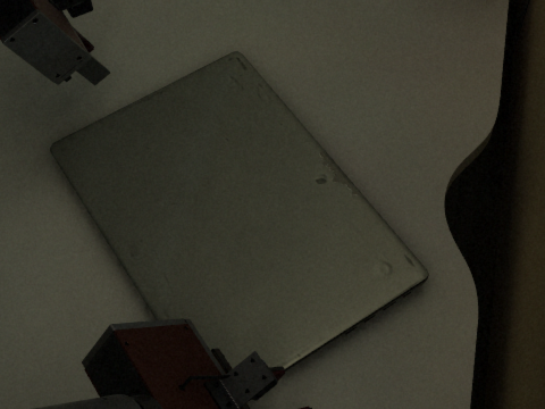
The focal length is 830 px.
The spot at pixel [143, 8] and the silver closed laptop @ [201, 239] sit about 14.3 inches from each other.
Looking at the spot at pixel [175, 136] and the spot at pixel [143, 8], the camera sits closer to the spot at pixel [175, 136].
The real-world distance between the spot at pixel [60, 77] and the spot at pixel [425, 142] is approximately 15.7 inches.
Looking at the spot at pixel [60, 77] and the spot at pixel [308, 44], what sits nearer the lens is the spot at pixel [60, 77].
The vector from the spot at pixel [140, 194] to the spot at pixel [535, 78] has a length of 17.6 inches.
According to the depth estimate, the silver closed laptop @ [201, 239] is 33.4 inches from the camera.
